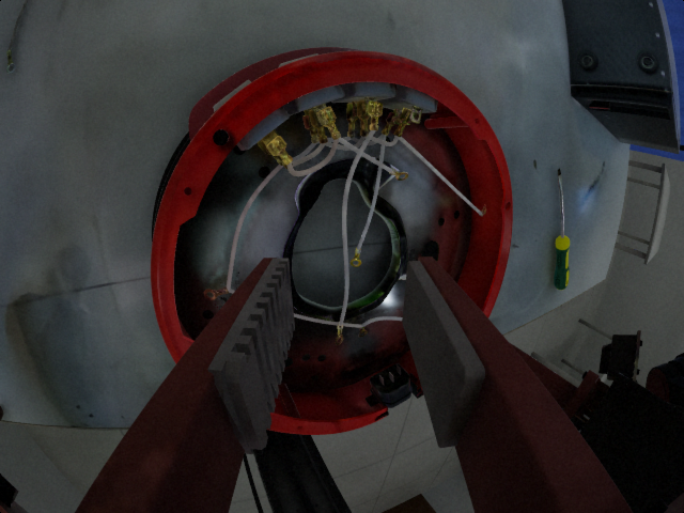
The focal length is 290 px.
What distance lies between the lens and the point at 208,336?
40 millimetres

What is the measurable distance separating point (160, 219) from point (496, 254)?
8.20 inches

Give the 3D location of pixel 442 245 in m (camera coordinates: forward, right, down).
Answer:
(0.209, 0.075, -0.008)

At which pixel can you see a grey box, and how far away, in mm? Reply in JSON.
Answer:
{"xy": [604, 81], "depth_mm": 230}

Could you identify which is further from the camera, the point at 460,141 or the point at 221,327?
the point at 460,141

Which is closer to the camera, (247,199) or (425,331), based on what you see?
(425,331)

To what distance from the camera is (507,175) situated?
0.157 metres

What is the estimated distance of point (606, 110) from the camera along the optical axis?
28.4 centimetres

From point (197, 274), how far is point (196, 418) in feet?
0.428

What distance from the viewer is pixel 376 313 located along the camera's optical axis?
0.652 ft

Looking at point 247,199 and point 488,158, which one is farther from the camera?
point 488,158

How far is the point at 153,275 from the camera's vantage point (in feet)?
0.310

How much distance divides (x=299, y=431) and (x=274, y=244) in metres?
0.111

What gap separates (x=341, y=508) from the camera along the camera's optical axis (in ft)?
1.349

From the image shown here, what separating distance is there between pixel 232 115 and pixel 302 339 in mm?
139

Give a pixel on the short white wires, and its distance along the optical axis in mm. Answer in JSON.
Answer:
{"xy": [384, 135], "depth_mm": 149}

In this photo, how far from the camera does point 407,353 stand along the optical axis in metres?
0.232

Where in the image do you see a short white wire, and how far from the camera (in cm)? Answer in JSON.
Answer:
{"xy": [273, 148], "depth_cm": 10.4}

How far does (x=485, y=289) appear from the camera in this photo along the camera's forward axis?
20.5cm

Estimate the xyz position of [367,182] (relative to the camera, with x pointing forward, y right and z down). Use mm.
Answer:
(167, 15, -43)
